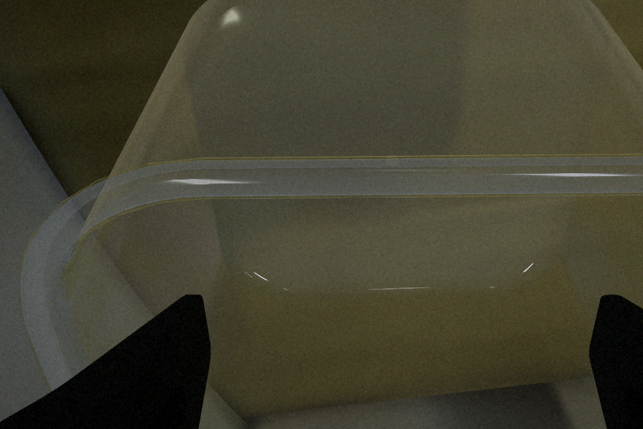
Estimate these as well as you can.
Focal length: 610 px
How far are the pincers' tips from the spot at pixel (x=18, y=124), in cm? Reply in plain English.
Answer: Distance from the fingertips to the spot at pixel (x=18, y=124): 13.8 centimetres.
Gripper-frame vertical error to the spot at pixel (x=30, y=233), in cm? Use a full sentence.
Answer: For the arm to point straight at the spot at pixel (x=30, y=233), its up/down shift in the gripper's own frame is 2.9 centimetres down.
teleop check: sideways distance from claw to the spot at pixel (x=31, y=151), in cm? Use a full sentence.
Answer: The left/right displacement of the spot at pixel (x=31, y=151) relative to the tool tip is 10.8 centimetres left.
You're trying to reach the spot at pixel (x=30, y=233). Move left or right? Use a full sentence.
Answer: Relative to the end effector, the spot at pixel (x=30, y=233) falls on the left.
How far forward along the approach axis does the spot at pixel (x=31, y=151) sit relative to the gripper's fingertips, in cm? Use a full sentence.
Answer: Along the tool axis, the spot at pixel (x=31, y=151) sits beyond the tool tip by 8.4 centimetres.
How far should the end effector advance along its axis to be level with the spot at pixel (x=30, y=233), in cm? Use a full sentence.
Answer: Counting only the direction the gripper points, the spot at pixel (x=30, y=233) is ahead of the jaw tips by 6.8 centimetres.
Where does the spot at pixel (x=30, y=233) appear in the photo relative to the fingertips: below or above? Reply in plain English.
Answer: The spot at pixel (x=30, y=233) appears above the fingertips in the photo.
